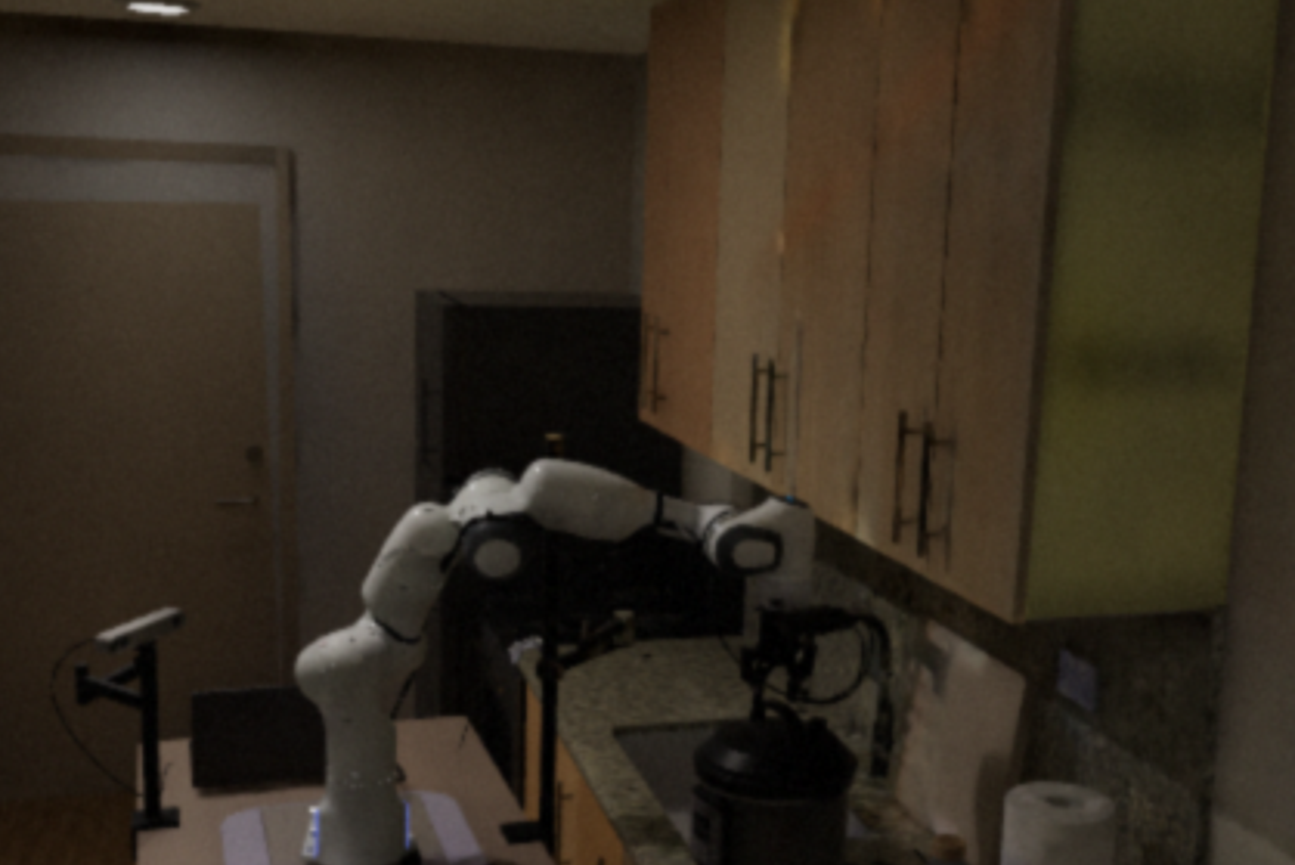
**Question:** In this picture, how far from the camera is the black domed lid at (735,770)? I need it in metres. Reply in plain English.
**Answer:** Depth: 2.45 m.

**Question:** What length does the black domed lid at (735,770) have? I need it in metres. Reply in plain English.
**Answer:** Looks like 0.26 m.

